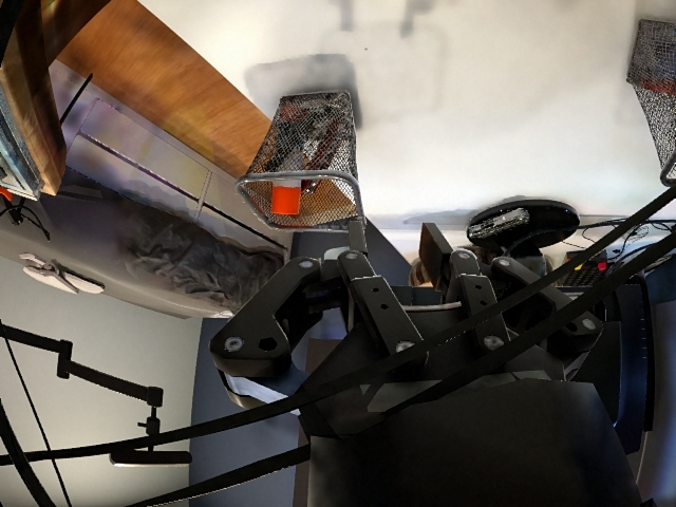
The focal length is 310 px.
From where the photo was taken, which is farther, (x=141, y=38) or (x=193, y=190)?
(x=193, y=190)

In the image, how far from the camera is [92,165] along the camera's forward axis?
1005 mm

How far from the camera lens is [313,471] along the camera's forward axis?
5.3cm

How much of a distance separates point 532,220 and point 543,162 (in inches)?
5.14

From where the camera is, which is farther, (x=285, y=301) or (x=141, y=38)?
(x=141, y=38)

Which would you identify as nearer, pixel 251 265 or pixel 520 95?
pixel 520 95

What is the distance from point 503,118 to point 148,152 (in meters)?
1.54

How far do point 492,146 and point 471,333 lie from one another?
291mm

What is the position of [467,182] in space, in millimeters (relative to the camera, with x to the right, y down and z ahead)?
(170, -94, 370)

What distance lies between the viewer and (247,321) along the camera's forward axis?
3.54 inches

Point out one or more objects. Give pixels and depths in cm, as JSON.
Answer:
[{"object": "gray pen holder", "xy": [246, 177], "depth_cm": 21.4}]

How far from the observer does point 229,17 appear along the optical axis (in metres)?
0.18

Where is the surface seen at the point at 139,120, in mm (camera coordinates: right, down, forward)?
(-995, -666, 1210)

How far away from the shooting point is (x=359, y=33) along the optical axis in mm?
193

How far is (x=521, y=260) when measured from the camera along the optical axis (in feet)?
1.37

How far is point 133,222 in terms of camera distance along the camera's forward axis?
3.886ft

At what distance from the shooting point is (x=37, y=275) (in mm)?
1069

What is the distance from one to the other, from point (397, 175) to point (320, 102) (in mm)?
165
